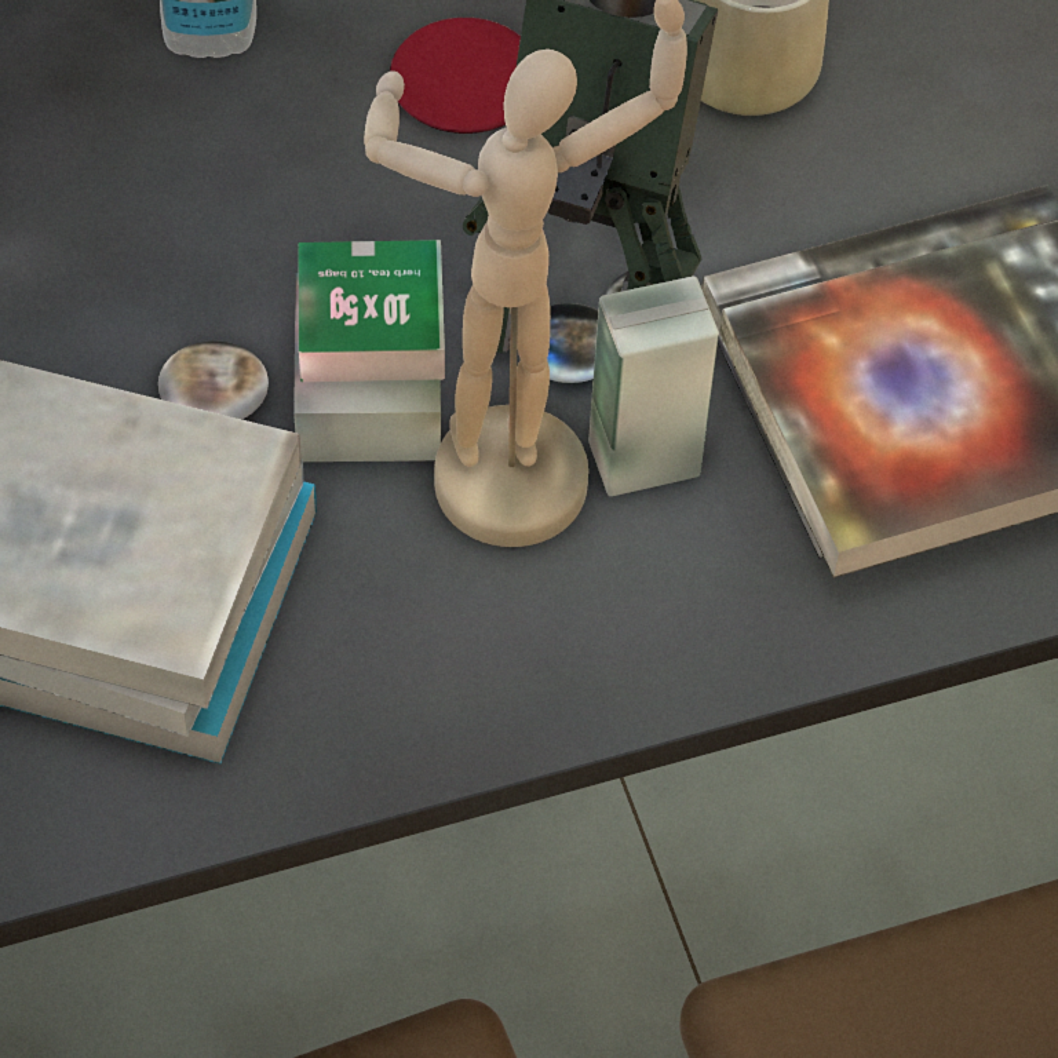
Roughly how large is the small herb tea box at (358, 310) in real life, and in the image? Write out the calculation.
Real span ≈ 7.7 cm
Edges: (299, 312), (443, 309)
Apparent span = √((443 − 299)² + (312 − 309)²) = 144 px
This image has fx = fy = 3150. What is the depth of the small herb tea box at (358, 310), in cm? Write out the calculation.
Depth = focal length × real span / apparent span = 3150 × 7.7 / 144 = 168.4 cm
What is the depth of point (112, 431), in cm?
162.2
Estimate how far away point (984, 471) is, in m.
1.658
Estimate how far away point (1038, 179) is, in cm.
183.4
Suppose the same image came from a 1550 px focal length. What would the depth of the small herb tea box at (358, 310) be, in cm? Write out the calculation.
Depth = focal length × real span / apparent span = 1550 × 7.7 / 144 = 82.9 cm
